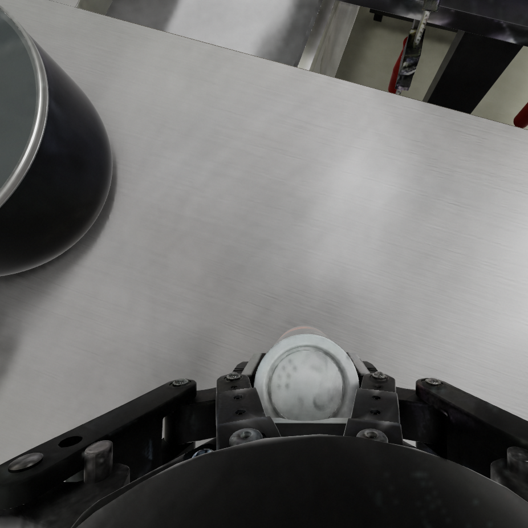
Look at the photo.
**Question:** Specify the displacement of the fingertips to the black cooking pot at column 69, row 149, resolved along the gripper's left-right, up-down and forward-back axes. Reply in plain English.
**Answer:** Relative to the jaws and in their own frame, the black cooking pot at column 69, row 149 is 20.4 centimetres left, 15.9 centimetres up and 9.8 centimetres forward.

